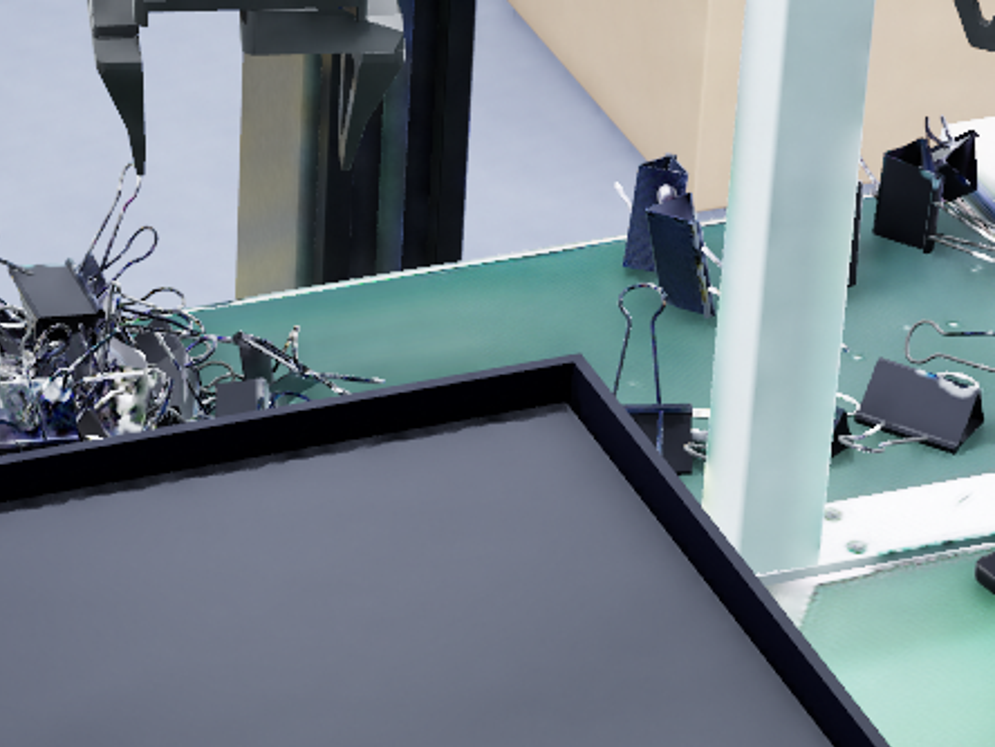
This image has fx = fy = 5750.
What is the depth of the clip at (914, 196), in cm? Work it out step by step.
True size: about 4.9 cm
Endpoints: (876, 203), (976, 186)
Size in pixels = sqrt((976 - 876)^2 + (203 - 186)^2) = 101 px
Distance = focal length * true size / size in pixels = 5750 * 4.9 / 101 = 279.0 cm
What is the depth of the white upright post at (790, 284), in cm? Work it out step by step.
True size: about 5.5 cm
Endpoints: (721, 277), (846, 290)
Size in pixels = sqrt((846 - 721)^2 + (290 - 277)^2) = 126 px
Distance = focal length * true size / size in pixels = 5750 * 5.5 / 126 = 251.0 cm
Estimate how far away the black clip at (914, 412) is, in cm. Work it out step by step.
True size: about 5.5 cm
Endpoints: (861, 402), (979, 426)
Size in pixels = sqrt((979 - 861)^2 + (426 - 402)^2) = 120 px
Distance = focal length * true size / size in pixels = 5750 * 5.5 / 120 = 263.5 cm
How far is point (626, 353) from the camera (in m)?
2.701
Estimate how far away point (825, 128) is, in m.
2.424
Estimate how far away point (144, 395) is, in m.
2.561
